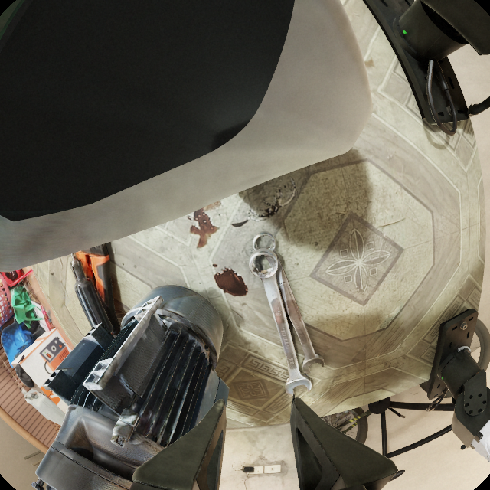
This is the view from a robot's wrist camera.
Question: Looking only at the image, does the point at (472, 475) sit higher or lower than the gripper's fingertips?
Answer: Lower.

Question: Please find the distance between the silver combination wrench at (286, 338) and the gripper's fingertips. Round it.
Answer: 15 cm.

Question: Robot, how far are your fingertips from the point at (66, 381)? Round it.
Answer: 17 cm.

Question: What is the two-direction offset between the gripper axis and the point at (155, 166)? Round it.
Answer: 5 cm left; 13 cm up.

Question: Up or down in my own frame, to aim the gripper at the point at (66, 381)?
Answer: Down.

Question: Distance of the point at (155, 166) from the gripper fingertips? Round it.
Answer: 14 cm.

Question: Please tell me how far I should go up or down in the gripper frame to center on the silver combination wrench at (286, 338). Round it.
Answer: 3 cm down.

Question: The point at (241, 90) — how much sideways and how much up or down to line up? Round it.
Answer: 1 cm left; 19 cm up.

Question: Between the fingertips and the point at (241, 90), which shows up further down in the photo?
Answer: The fingertips.

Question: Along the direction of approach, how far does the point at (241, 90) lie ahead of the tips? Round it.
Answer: 3 cm.

